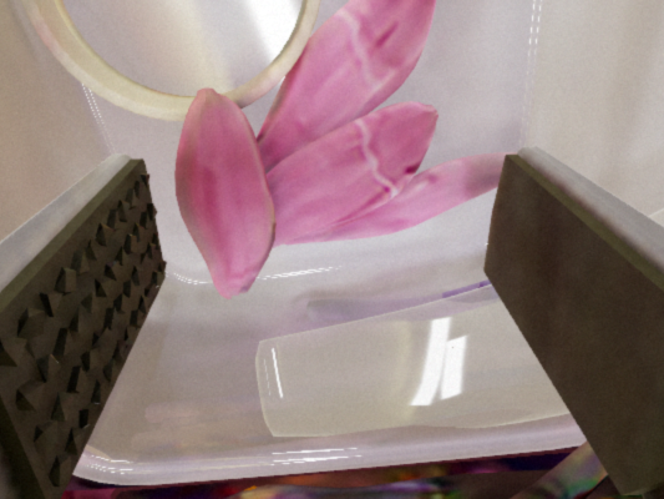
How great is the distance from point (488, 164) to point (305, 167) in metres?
0.04

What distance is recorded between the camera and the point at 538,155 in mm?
82

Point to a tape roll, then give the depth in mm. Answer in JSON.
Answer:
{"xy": [57, 36], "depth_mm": 86}

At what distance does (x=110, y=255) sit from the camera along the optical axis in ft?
0.23

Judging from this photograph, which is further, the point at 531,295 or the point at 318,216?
the point at 318,216

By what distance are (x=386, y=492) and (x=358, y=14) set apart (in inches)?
3.77

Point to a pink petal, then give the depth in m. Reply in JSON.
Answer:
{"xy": [217, 157], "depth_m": 0.092}

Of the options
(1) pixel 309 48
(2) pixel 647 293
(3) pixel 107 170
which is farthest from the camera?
(1) pixel 309 48

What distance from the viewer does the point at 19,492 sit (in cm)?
4.9

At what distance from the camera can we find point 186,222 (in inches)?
3.88

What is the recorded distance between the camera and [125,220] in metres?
0.07

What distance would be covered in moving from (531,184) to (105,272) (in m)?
0.07

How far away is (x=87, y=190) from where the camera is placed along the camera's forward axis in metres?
0.07

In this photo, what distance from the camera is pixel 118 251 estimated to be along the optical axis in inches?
2.79

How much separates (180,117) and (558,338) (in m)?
0.08

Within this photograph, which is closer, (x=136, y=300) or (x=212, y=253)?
(x=136, y=300)

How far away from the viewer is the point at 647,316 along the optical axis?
51 millimetres

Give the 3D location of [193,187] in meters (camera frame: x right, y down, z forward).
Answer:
(-0.027, -0.012, 0.093)

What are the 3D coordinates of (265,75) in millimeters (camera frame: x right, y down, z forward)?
(-13, -33, 92)
